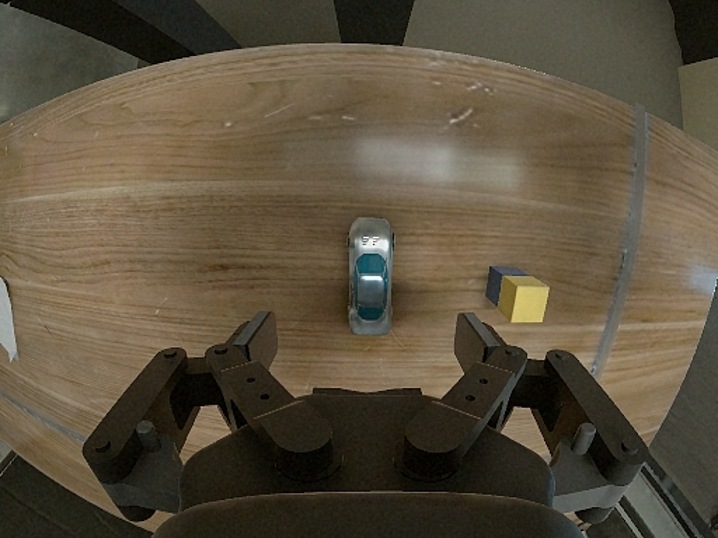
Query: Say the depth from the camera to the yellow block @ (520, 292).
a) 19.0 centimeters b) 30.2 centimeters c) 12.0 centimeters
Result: a
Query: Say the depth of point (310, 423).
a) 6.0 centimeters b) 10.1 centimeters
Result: a
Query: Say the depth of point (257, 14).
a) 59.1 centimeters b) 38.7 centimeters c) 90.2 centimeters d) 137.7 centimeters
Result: c
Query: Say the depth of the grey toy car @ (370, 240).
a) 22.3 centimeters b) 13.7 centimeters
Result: a
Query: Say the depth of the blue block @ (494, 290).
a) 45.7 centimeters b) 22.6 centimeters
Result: b
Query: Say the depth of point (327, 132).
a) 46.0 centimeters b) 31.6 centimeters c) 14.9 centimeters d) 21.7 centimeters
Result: d
